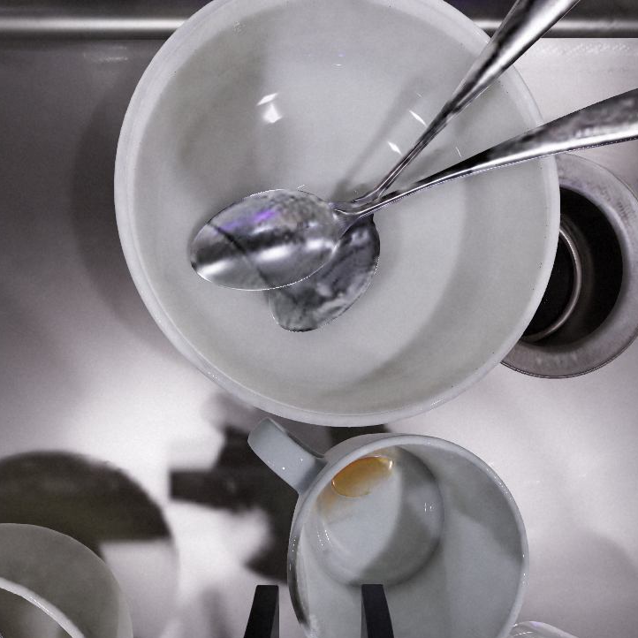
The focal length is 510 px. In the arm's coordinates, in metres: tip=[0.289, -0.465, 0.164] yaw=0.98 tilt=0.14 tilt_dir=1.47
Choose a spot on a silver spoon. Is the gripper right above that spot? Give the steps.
Silver spoon: at (512, 41)
Where the gripper would land: (305, 534)
Gap right in the image ≈ 0.071 m
Gap up in the image ≈ 0.198 m
Image right, in the arm's axes = (cos(yaw), sin(yaw)) = (cos(0.98), sin(0.98)) = (0.557, 0.830)
Image up, in the arm's axes = (-sin(yaw), cos(yaw)) = (-0.830, 0.557)
Move = gap right × image right + gap up × image up = 0.071 × (0.557, 0.830) + 0.198 × (-0.830, 0.557) = (-0.125, 0.169) m
Target = tip + move = (0.289, -0.465) + (-0.125, 0.169) = (0.164, -0.296) m
Length of the move = √((-0.125)² + 0.169²) = 0.210 m
Lined up (within 0.02 m)? 0.210 ≥ 0.02, so no
